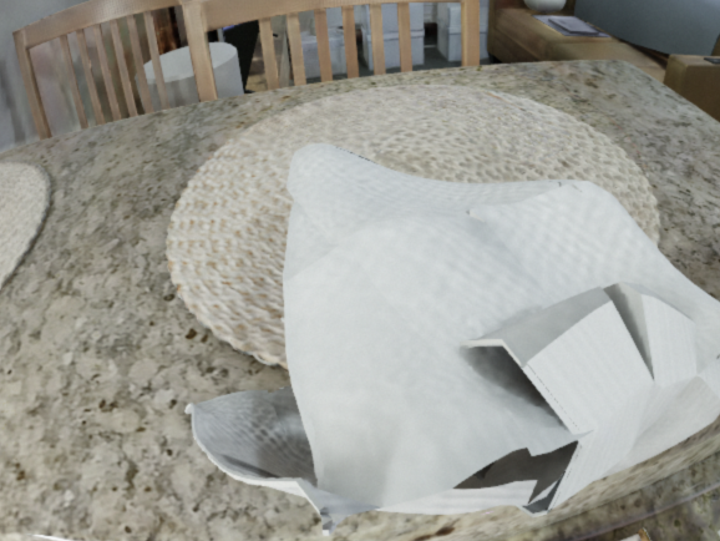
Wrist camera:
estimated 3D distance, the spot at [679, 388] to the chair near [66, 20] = 49.3 inches.
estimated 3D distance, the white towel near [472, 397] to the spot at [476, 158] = 12.6 inches.
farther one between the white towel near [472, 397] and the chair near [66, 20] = The chair.
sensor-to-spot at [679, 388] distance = 4.4 inches.
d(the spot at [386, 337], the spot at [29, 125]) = 51.5 inches.
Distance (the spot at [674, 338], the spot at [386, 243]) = 3.4 inches.
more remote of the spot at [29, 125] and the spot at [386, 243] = The spot at [29, 125].
